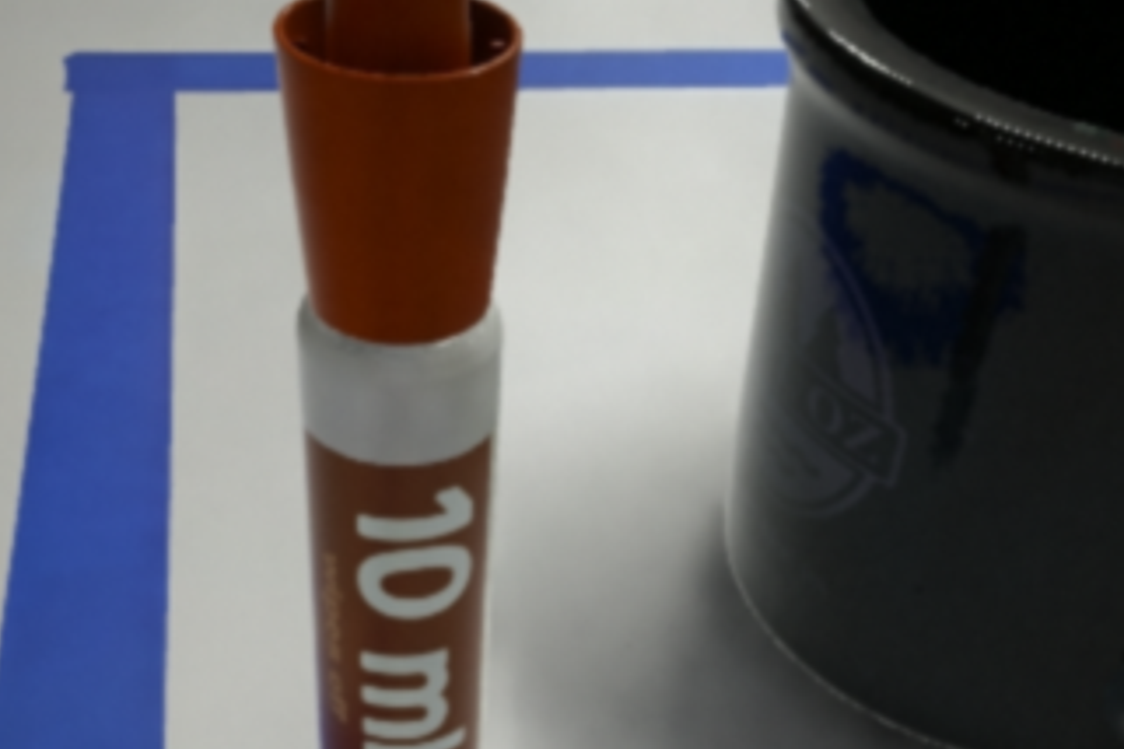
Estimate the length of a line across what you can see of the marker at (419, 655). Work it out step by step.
Actual size ≈ 1.6 cm
Opposite edges: (315, 653), (485, 657)
Size in pixels = √((485 − 315)² + (657 − 653)²) = 170 px
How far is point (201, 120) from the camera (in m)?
0.356
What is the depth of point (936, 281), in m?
0.178
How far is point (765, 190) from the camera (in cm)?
34.9
